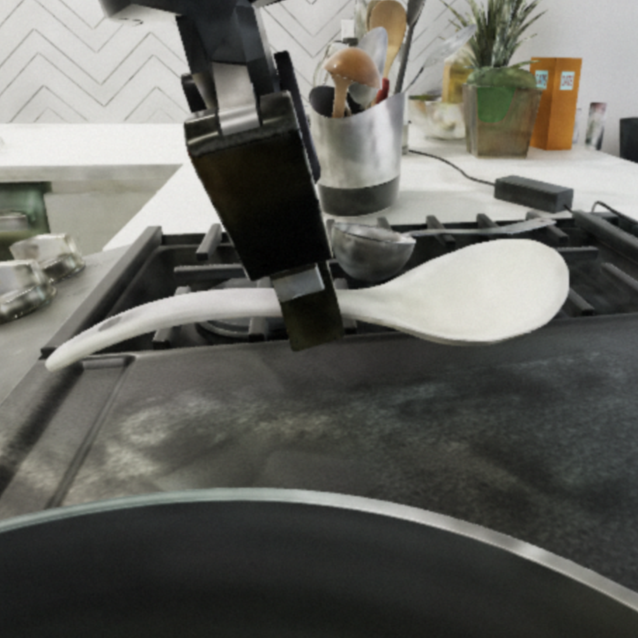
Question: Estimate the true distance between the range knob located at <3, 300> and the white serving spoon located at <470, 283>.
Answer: About 394 mm.

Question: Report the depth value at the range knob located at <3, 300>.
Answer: It's roughly 477 mm from the lens.

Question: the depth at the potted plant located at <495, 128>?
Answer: The camera is 1035 mm from the potted plant located at <495, 128>.

